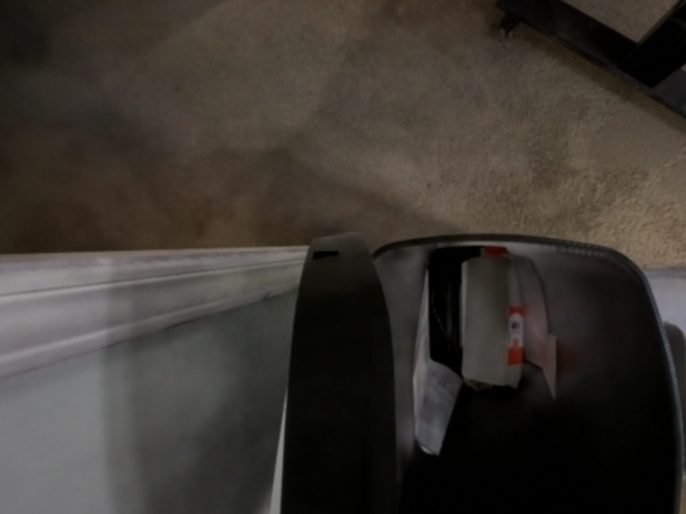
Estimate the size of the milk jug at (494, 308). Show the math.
Physical size ≈ 22.7 cm
Edge pixels: (491, 383), (497, 253)
Size in the image = √((497 − 491)² + (383 − 253)²) = 130 px
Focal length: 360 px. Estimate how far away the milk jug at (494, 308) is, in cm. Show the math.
Depth = focal length × physical size / size in the image = 360 × 22.7 / 130 = 62.9 cm
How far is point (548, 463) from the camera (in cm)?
53.3
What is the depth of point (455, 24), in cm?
88.5
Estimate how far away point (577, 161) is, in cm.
84.5
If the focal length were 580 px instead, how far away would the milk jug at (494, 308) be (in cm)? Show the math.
Depth = focal length × physical size / size in the image = 580 × 22.7 / 130 = 101.3 cm
